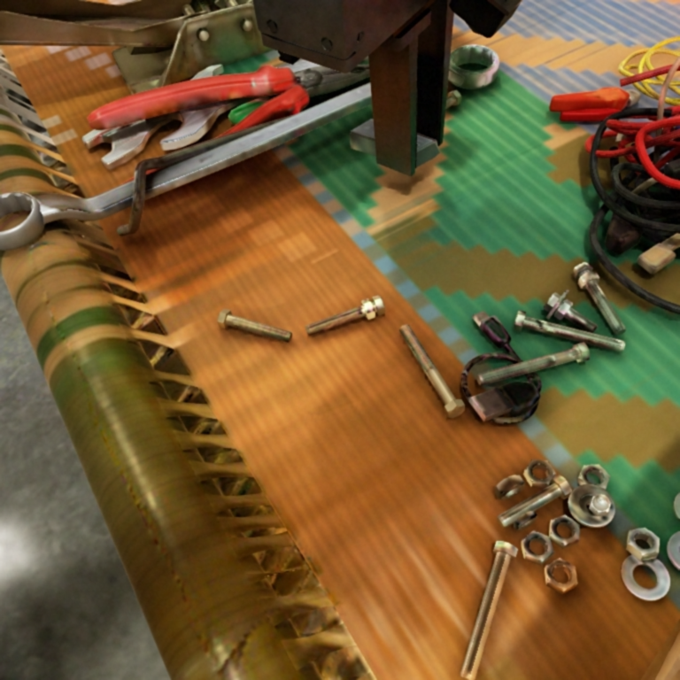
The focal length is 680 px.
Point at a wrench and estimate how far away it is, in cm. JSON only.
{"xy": [121, 151], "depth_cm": 43.4}
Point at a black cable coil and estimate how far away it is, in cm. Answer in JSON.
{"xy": [635, 227], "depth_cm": 35.1}
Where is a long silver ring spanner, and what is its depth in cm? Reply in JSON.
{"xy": [270, 139], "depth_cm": 40.1}
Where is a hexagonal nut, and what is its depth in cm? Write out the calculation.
Pixel: (549, 568)
Opposite edges: (546, 584), (575, 567)
Apparent span = sqrt((575 - 546)^2 + (584 - 567)^2) = 34 px
Actual span ≈ 1.3 cm
Distance = focal length * actual span / apparent span = 680 * 1.3 / 34 = 26.0 cm
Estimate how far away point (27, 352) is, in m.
0.921
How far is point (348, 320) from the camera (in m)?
0.343
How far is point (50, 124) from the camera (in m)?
0.469
